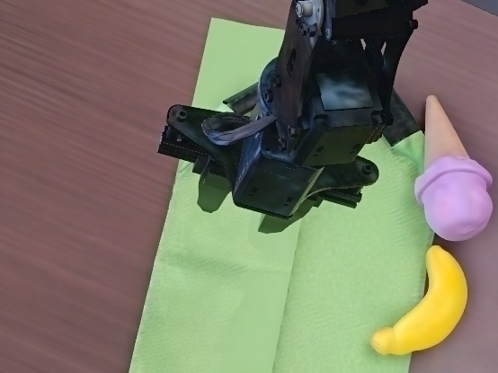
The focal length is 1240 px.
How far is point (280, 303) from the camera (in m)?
0.67
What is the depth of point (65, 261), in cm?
67.8
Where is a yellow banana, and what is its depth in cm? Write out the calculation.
Pixel: (445, 317)
Edges: (397, 354), (458, 263)
Size in pixels = √((458 − 397)² + (354 − 263)²) = 110 px
True size ≈ 5.9 cm
Distance = focal length × true size / size in pixels = 1240 × 5.9 / 110 = 66.5 cm
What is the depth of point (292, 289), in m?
0.68
